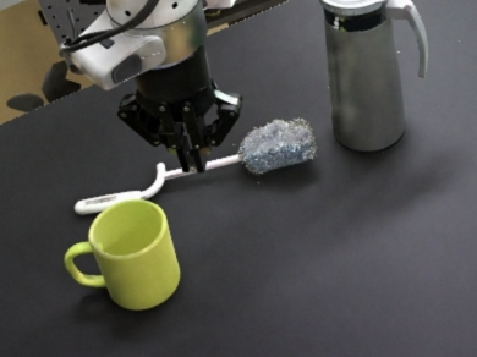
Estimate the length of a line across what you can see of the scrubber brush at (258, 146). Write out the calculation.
True size ≈ 5.6 cm
Endpoints: (253, 129), (266, 172)
Apparent size = √((266 − 253)² + (172 − 129)²) = 45 px
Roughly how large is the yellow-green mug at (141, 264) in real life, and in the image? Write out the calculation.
True size ≈ 12.2 cm
Endpoints: (92, 222), (173, 291)
Apparent size = √((173 − 92)² + (291 − 222)²) = 106 px
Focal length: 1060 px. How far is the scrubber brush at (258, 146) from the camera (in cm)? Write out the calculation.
Distance from the camera = focal length × true size / apparent size = 1060 × 5.6 / 45 = 131.9 cm
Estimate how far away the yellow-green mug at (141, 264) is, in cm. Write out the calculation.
Distance from the camera = focal length × true size / apparent size = 1060 × 12.2 / 106 = 122.0 cm
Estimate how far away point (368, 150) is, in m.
1.347
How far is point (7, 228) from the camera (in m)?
1.324
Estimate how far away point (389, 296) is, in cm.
117.8
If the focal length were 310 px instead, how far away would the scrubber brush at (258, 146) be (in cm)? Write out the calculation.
Distance from the camera = focal length × true size / apparent size = 310 × 5.6 / 45 = 38.6 cm
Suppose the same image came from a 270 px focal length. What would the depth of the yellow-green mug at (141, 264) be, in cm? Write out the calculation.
Distance from the camera = focal length × true size / apparent size = 270 × 12.2 / 106 = 31.1 cm
